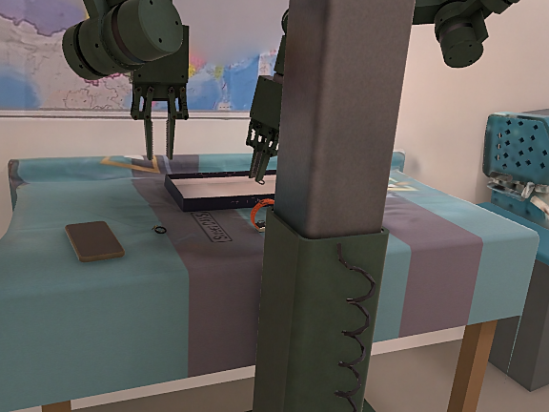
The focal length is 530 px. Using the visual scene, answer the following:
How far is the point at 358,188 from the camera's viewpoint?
0.728 meters

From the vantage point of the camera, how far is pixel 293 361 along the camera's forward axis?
30.74 inches

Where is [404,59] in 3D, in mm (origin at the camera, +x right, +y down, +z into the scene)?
(169, -190, 691)

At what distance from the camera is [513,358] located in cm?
186.3

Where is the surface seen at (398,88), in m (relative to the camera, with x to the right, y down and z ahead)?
(0.164, -0.155, 0.701)

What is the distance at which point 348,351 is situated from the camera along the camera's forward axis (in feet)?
2.658

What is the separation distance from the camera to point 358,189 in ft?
2.392

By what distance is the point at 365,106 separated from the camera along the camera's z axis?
0.690 meters

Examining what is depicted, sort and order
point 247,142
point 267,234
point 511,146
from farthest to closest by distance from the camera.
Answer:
point 511,146, point 247,142, point 267,234

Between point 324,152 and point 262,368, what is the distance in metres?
0.405

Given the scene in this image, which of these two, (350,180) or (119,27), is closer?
(119,27)

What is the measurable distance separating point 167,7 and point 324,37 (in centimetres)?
19.0

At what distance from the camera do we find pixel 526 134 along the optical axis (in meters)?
1.638

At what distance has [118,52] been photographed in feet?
1.927

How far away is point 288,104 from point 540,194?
122.7cm

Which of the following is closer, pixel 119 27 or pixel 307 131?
pixel 119 27

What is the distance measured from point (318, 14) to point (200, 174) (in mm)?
715

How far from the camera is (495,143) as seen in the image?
1.743 m

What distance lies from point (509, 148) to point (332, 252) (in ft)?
3.924

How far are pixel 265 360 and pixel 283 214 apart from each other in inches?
10.14

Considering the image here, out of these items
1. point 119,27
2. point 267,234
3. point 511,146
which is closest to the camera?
point 119,27

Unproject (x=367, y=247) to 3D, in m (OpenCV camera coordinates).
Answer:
(0.132, 0.059, 0.757)
